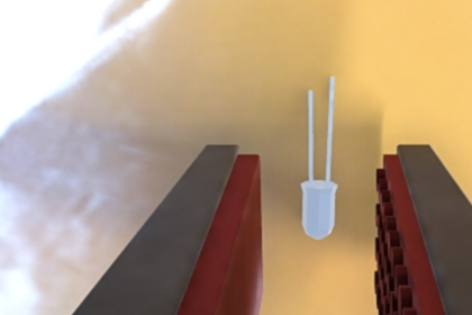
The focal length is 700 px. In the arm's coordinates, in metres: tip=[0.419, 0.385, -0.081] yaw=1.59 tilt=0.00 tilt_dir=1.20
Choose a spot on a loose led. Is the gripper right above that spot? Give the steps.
Loose led: pixel (319, 213)
Spot straight below the gripper: (318, 205)
Offset right in the picture ≈ 0.001 m
Offset up in the picture ≈ -0.001 m
Picture right, in the arm's axes = (cos(yaw), sin(yaw)) = (cos(1.59), sin(1.59)) = (-0.019, 1.000)
Picture up, in the arm's axes = (-sin(yaw), cos(yaw)) = (-1.000, -0.019)
Move = offset right × picture right + offset up × picture up = 0.001 × (-0.019, 1.000) + (-0.001) × (-1.000, -0.019) = (0.001, 0.001) m
New position = tip + move = (0.419, 0.385) + (0.001, 0.001) = (0.420, 0.386) m
Distance to move = √(0.001² + 0.001²) = 0.001 m
Lined up (within 0.02 m)? 0.001 < 0.02, so yes
